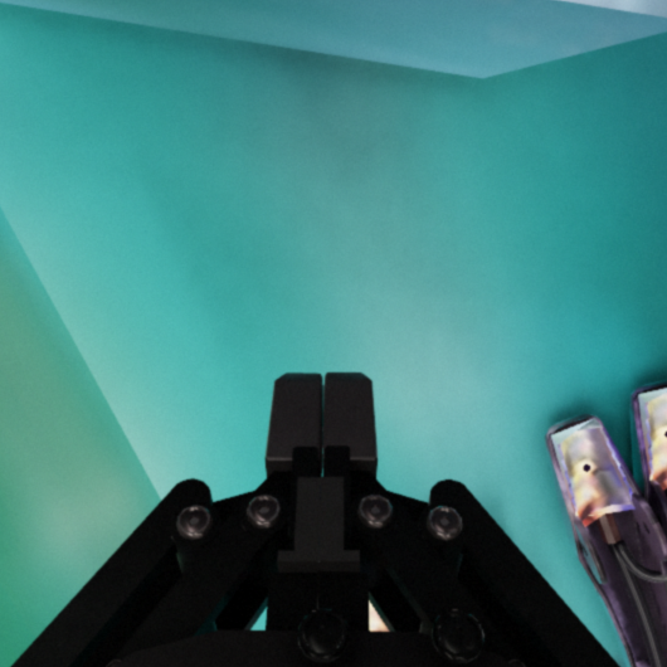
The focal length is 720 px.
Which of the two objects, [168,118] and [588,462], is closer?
[168,118]

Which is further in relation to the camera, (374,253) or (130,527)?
(130,527)

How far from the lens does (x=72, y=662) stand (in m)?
0.089

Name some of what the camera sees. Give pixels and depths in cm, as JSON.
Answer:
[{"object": "dark purple clamp", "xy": [650, 535], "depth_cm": 24.9}]

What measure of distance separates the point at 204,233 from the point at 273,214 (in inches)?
0.97

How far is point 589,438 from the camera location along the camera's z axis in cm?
25.3

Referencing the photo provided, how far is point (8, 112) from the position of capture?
0.774 feet

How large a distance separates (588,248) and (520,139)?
1.74 inches

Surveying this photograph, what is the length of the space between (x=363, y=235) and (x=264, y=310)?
0.141 ft

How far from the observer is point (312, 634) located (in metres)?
0.083

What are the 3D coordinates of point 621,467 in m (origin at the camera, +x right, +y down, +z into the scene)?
(0.100, 0.047, 0.250)

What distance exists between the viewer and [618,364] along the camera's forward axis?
0.838ft

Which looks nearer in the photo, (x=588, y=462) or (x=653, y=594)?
(x=588, y=462)

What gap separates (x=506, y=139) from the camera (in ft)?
0.767

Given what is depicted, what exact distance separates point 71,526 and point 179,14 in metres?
0.204

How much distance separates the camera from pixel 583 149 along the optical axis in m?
0.234

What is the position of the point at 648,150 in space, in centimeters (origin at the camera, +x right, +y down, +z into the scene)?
(10.3, -6.0, 23.4)

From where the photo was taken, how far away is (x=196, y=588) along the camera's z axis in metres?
0.096
